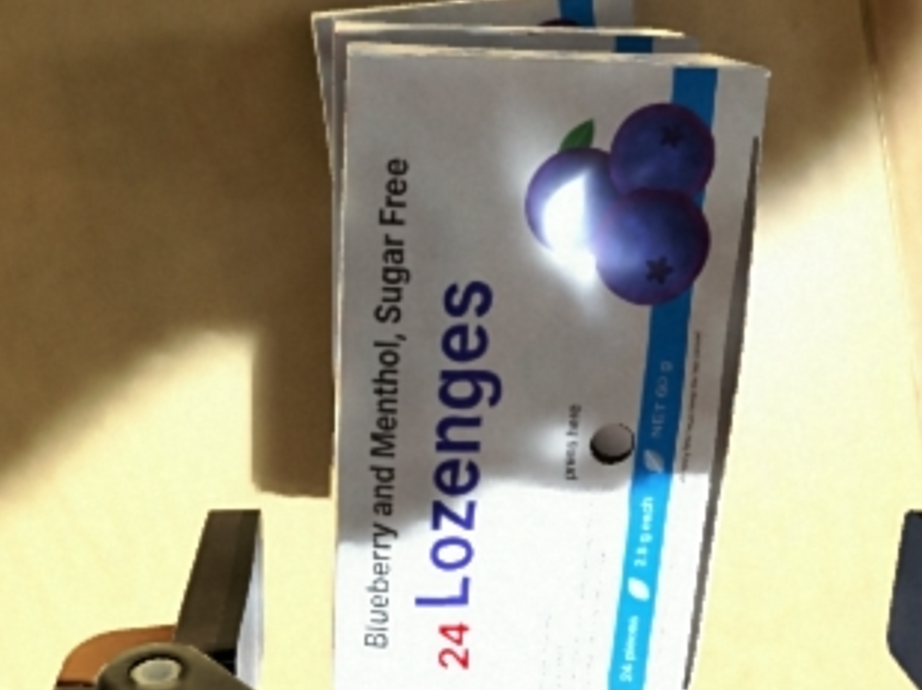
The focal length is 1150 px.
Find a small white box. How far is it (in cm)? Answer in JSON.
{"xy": [514, 496], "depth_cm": 19.3}
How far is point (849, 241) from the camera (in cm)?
27.6
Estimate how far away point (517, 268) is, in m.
0.18
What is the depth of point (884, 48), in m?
0.26
